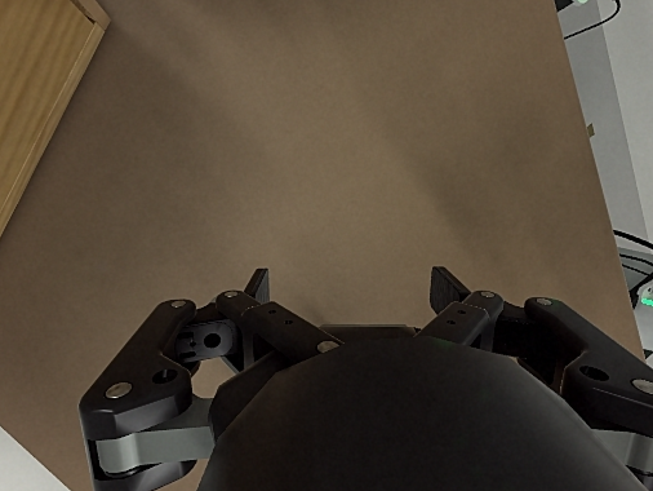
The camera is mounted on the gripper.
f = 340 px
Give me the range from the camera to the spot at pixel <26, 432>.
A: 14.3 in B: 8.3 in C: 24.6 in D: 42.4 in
A
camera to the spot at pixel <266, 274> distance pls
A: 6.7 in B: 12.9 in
A
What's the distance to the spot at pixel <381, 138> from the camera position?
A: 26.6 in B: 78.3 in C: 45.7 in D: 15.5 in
D
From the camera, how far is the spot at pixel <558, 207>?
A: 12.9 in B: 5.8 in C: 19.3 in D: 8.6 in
C
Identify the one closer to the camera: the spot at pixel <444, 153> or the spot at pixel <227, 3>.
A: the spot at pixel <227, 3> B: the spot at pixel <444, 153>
A
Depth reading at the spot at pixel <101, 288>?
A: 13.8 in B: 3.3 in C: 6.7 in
A
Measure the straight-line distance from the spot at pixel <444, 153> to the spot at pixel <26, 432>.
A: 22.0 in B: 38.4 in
A
